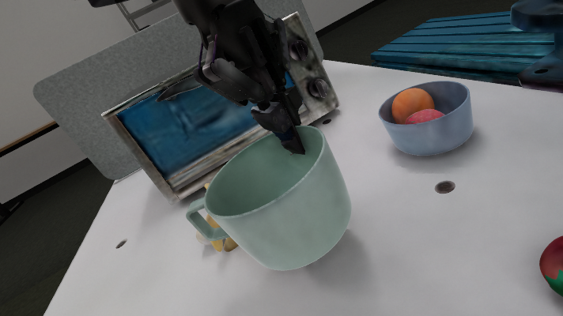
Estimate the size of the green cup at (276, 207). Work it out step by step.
Actual span: about 11.2 cm
Endpoints: (238, 244), (333, 154)
Apparent span = sqrt((333 - 238)^2 + (244 - 154)^2) = 131 px
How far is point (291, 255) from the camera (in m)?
0.248
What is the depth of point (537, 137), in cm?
32.7
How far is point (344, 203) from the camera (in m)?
0.267
